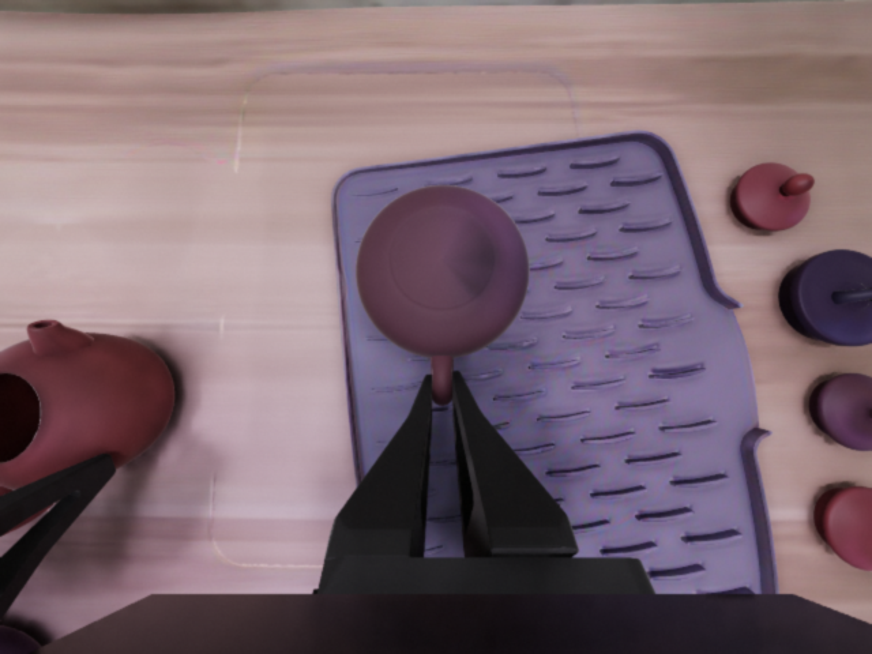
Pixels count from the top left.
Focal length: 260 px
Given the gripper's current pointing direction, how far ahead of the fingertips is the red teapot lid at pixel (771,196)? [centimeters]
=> approx. 9.2 centimeters
